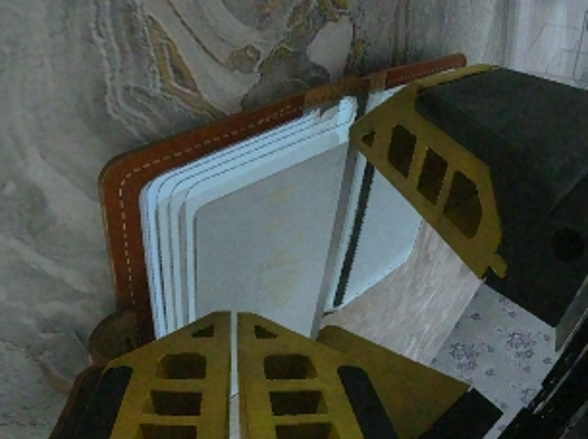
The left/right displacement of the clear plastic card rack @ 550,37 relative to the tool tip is 166 mm to the right.
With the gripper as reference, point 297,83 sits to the right.
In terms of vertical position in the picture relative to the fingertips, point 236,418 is further down.
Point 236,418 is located 99 mm from the end effector's fingertips.
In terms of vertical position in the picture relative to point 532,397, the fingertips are further up.
